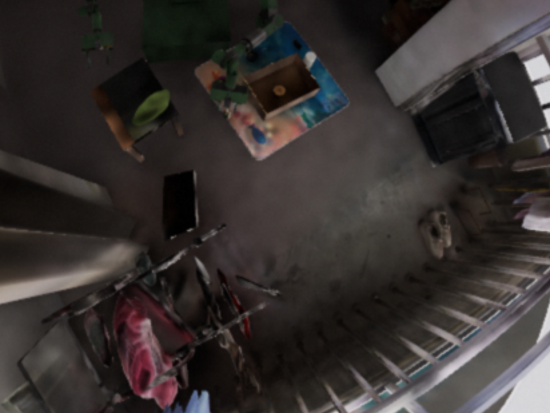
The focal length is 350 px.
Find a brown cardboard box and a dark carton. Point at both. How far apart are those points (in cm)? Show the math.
Brown cardboard box: pixel (303, 87), depth ≈ 163.2 cm
Dark carton: pixel (182, 221), depth ≈ 187.6 cm
Gap in the image plane ≈ 91.8 cm
Depth gap = 187.6 − 163.2 = 24.4 cm
Straight-line distance = √(gap in the image plane² + depth gap²) = √(91.8² + 24.4²) = 95.0 cm
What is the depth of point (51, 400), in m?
1.14
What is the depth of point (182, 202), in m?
1.87
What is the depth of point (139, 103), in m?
1.57
